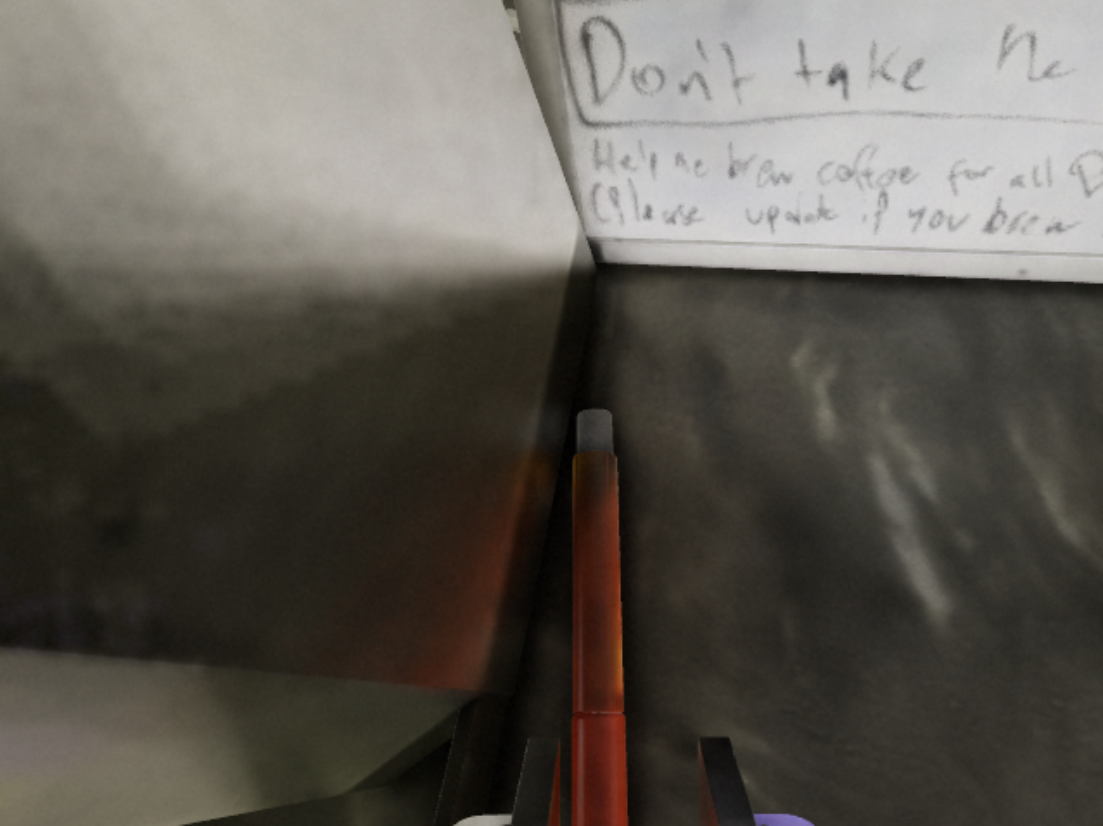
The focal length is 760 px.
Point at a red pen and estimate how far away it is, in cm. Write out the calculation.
Pixel: (588, 602)
Opposite edges: (595, 408), (599, 711)
Size in the image = sqrt((599 - 595)**2 + (711 - 408)**2) = 303 px
Real size ~ 10.9 cm
Depth = focal length * real size / size in the image = 760 * 10.9 / 303 = 27.3 cm
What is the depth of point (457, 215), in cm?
18.9
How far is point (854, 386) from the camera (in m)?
0.300
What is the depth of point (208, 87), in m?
0.107
